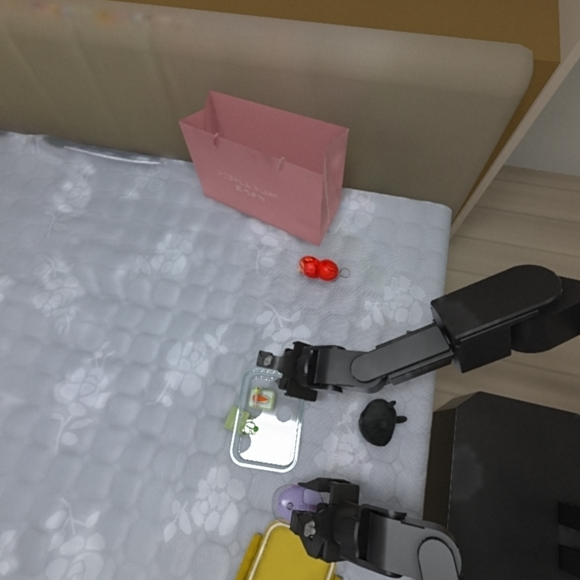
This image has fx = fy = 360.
1. What's the depth to the green toy keychain near [263, 396], in millimetres? Answer in JSON.
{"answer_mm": 773}
2. closest to cam between the black rounded toy near [375, 414] and the spot at [456, 423]? Answer in JSON.
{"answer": "black rounded toy near [375, 414]"}
3. Please report how much more distance separates the camera from the clear divided lunch box near [281, 444] than from the spot at [567, 302]. Give it in millimetres. Answer in JSON.
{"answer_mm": 264}
4. Of the two, the red keychain near [330, 272] and the pink paper shopping bag near [227, 141], which one is farther back? Answer in JSON.
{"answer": "red keychain"}
5. The spot at [351, 494] is how far from the camera, in millimetres? Answer in JSON.
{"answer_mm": 572}
6. how far away is the red keychain near [330, 272] from the green toy keychain near [263, 396]
Give it in millimetres. Answer in JSON.
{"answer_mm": 317}
